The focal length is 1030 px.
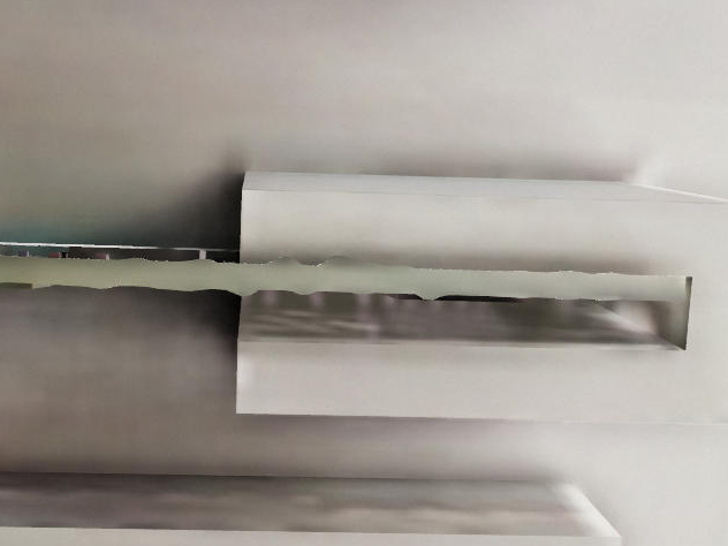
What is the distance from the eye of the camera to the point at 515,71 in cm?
9.3

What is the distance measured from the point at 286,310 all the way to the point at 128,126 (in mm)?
23

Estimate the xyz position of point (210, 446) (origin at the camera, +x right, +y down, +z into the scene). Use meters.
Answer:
(-0.014, 0.016, 0.095)

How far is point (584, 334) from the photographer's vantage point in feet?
0.25

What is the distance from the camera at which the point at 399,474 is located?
98 millimetres

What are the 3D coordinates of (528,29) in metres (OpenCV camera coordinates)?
(0.014, -0.022, 0.093)

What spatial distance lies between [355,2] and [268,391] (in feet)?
0.13

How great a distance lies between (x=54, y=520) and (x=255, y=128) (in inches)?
1.48

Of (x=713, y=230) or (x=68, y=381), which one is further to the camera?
(x=68, y=381)

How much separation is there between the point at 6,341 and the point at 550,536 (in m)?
0.05

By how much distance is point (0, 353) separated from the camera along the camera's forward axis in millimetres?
92

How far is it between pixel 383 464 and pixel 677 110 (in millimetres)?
42

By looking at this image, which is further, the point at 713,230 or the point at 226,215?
the point at 226,215

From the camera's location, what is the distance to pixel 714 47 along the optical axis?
0.10 m

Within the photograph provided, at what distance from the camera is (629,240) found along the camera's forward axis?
0.07 meters

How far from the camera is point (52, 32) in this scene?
88mm

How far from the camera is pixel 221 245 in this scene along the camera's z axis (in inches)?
3.65

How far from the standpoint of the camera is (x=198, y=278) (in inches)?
2.48

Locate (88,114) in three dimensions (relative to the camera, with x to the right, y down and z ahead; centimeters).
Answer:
(-2.4, -1.4, 9.0)
